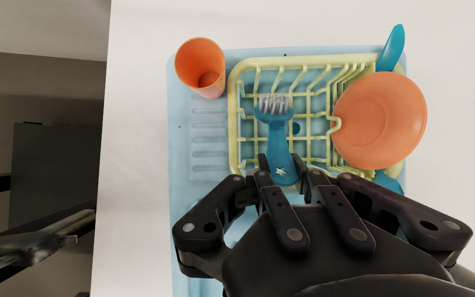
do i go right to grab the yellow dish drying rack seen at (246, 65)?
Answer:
Nope.
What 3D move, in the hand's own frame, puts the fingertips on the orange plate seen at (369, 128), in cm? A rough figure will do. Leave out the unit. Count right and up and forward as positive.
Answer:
9, 3, 2
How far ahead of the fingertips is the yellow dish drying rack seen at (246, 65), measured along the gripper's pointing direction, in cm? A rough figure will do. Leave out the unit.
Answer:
5
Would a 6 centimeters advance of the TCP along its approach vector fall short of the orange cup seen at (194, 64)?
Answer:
Nope.
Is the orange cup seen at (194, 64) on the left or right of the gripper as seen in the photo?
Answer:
left
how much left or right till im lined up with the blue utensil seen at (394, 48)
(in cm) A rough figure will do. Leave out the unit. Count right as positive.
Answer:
11
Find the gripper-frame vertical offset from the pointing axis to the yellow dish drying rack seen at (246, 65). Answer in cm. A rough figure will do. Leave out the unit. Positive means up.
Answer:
9
